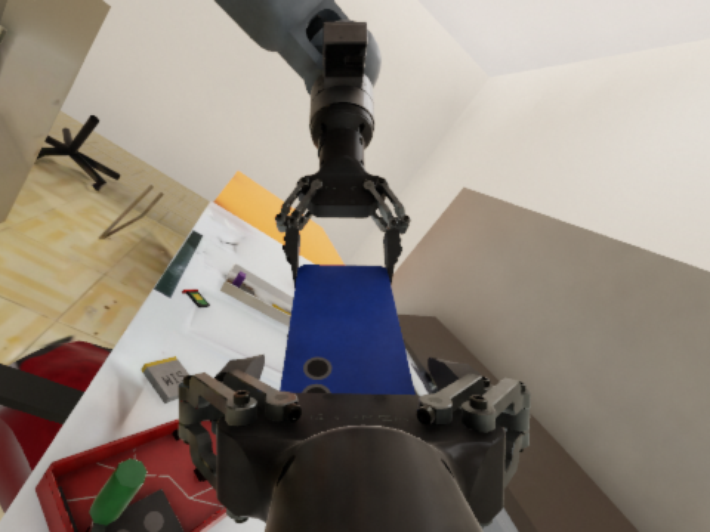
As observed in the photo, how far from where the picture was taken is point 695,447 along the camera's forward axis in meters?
0.451

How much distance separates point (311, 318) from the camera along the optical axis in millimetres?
268

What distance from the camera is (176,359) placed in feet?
1.148

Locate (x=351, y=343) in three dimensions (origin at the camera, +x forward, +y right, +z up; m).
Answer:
(0.250, -0.004, -0.056)

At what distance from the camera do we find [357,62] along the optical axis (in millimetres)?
371

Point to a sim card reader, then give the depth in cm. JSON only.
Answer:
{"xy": [164, 376], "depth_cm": 32.2}

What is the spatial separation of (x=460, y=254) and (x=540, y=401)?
427mm

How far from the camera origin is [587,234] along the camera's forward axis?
701mm

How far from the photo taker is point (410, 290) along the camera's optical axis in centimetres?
104.2

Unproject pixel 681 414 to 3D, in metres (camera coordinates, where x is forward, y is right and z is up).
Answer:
(0.476, 0.401, -0.185)

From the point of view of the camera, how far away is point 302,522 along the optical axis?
0.061 metres

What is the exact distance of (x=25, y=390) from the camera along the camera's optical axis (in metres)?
0.432

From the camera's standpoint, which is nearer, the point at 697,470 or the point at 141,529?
the point at 141,529

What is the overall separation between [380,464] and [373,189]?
296 millimetres

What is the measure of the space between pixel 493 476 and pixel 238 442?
76mm

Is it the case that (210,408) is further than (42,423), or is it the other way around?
(42,423)

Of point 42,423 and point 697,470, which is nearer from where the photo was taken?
point 697,470

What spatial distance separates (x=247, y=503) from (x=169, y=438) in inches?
9.29

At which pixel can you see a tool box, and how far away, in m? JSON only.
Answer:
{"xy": [264, 299], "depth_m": 0.624}
